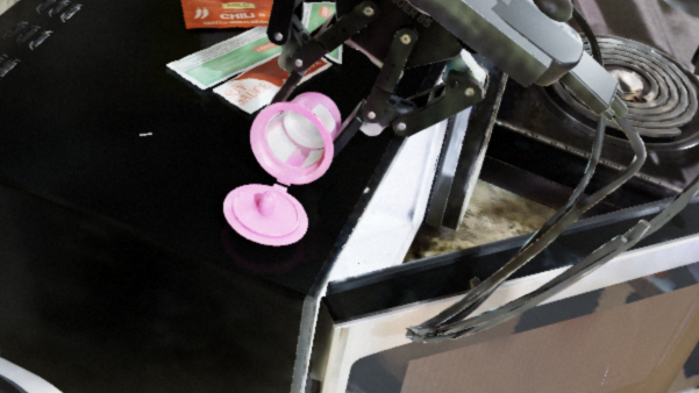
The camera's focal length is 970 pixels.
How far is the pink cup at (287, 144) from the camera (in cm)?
60.8
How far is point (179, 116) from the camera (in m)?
0.643
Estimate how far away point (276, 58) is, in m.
0.700
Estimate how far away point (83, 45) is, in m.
0.690
